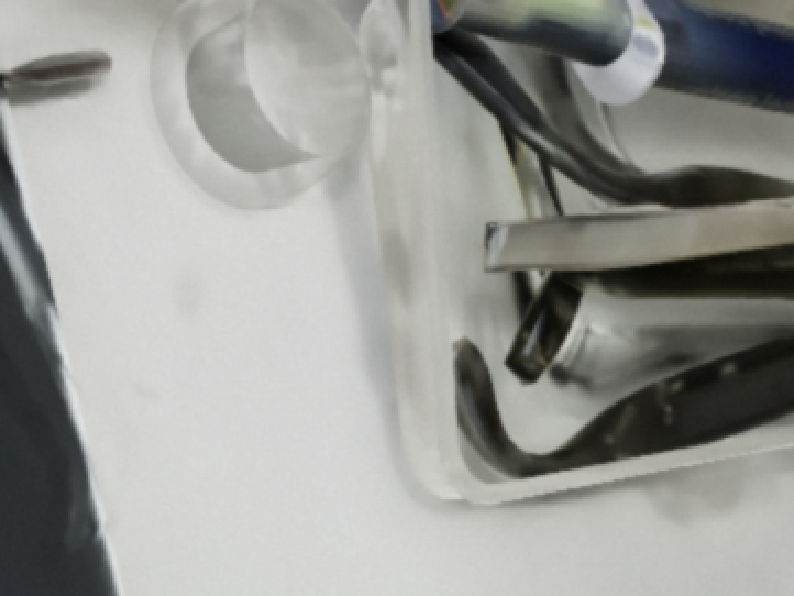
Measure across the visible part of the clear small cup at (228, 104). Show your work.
Actual span ≈ 3.7 cm
Opposite edges: (151, 104), (371, 104)
Apparent span = 371 − 151 = 220 px
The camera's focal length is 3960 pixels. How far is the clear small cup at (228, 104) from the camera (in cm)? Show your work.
Depth = focal length × actual span / apparent span = 3960 × 3.7 / 220 = 66.6 cm
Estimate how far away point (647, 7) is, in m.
0.713
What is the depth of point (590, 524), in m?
0.702
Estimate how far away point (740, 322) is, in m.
0.749
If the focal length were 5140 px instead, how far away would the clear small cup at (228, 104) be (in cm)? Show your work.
Depth = focal length × actual span / apparent span = 5140 × 3.7 / 220 = 86.4 cm
